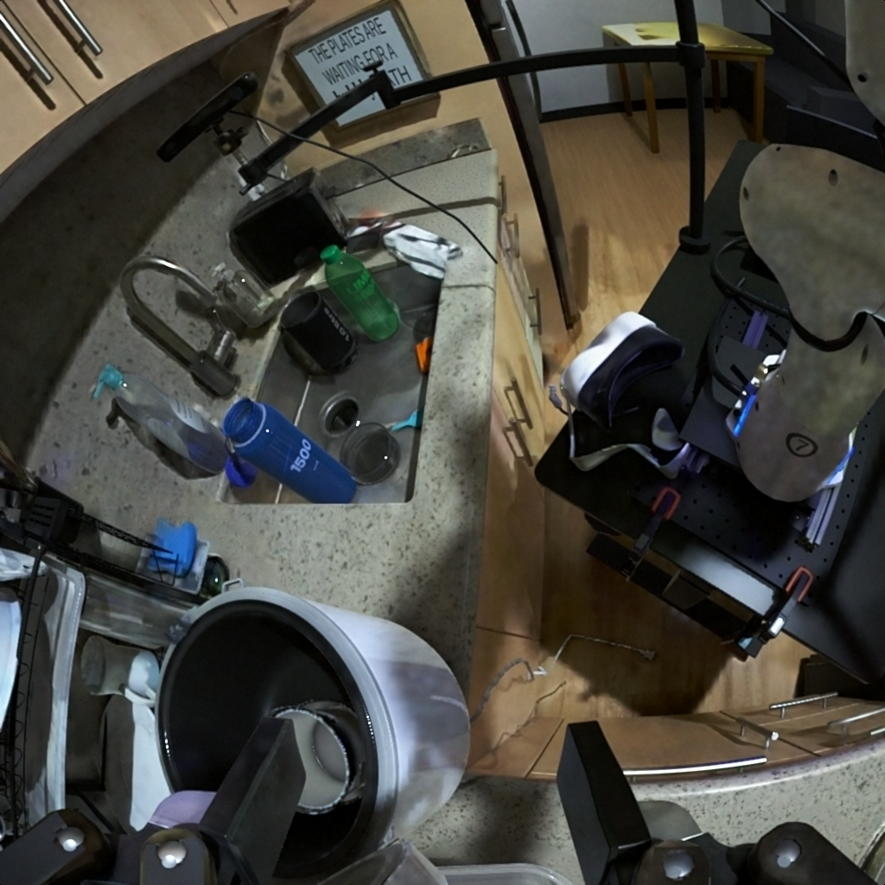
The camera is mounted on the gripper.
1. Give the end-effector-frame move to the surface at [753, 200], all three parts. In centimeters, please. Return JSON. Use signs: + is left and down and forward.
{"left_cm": -22.1, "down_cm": -23.0, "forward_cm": 14.6}
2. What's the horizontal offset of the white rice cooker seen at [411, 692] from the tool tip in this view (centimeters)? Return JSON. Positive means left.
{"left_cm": 2.0}
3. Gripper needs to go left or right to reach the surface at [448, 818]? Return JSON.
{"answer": "right"}
